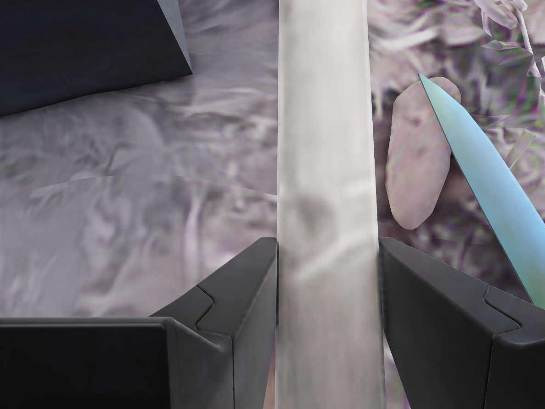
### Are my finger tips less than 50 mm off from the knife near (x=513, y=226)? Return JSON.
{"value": false}

